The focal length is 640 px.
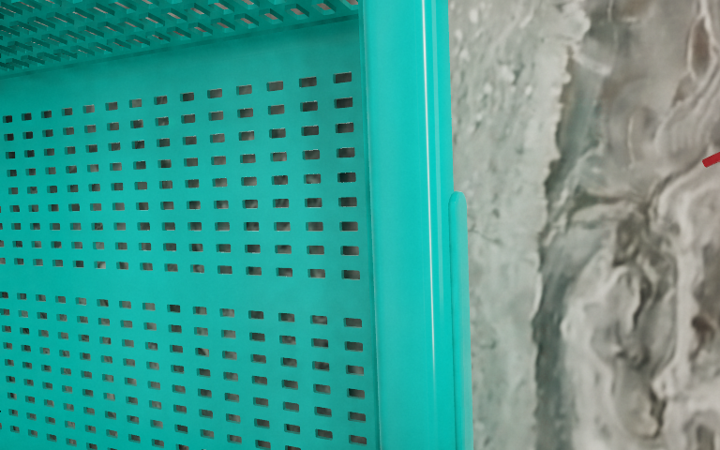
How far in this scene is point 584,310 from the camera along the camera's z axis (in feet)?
0.675

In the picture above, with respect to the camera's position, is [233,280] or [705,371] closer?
[705,371]

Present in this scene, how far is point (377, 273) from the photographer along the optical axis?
4.72 inches

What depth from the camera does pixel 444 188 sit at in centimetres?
11.5

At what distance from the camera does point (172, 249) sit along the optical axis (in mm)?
286

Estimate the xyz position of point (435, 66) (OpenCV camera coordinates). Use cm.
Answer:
(1.3, -2.8, 11.3)

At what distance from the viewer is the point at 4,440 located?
349 millimetres

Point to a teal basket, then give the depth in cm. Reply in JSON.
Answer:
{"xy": [422, 293], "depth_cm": 11.6}

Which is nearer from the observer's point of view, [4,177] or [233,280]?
[233,280]

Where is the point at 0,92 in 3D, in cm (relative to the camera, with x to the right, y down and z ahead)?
(-18.1, -6.7, 32.5)

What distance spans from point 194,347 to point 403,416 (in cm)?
17.9

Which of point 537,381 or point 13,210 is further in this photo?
point 13,210

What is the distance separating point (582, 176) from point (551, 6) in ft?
0.179

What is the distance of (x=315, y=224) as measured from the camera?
0.820 feet

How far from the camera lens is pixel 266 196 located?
25.4 centimetres

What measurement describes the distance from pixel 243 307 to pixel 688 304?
0.163 meters

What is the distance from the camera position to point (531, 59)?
0.207m

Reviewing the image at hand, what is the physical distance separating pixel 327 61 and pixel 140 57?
0.091 m
